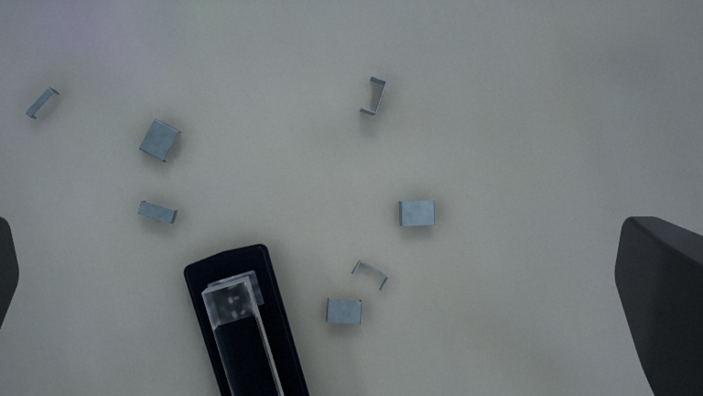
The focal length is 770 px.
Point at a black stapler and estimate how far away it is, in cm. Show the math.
Position in the image: (250, 320)
Edge pixels: (204, 341), (288, 317)
Apparent size = sqrt((288 - 204)**2 + (341 - 317)**2) = 87 px
Actual size ~ 3.2 cm
Distance = focal length * actual size / apparent size = 770 * 3.2 / 87 = 28.3 cm
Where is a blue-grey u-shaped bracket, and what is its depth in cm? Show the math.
Position in the image: (412, 210)
Edge pixels: (399, 213), (434, 212)
Apparent size = sqrt((434 - 399)**2 + (213 - 212)**2) = 35 px
Actual size ~ 1.3 cm
Distance = focal length * actual size / apparent size = 770 * 1.3 / 35 = 28.6 cm
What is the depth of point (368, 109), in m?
0.283
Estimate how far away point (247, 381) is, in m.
0.267
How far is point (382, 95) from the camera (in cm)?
28.3
